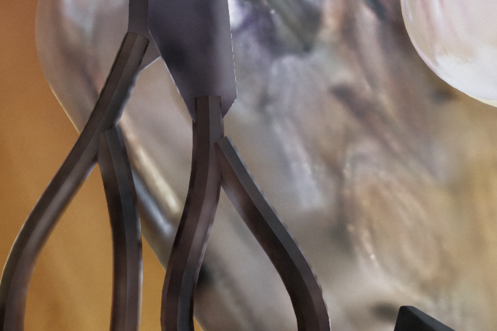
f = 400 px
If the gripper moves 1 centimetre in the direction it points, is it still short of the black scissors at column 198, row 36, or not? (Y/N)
Y.
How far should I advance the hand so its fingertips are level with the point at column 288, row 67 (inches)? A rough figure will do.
3 inches.
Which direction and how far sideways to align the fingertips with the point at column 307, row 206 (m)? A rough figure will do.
0.04 metres to the right.
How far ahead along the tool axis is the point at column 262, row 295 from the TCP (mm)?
8 millimetres.
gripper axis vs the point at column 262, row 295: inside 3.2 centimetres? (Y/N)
Y.
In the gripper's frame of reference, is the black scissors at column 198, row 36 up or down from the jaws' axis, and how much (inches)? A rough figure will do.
3 inches up.
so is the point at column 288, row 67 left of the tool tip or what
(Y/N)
N.
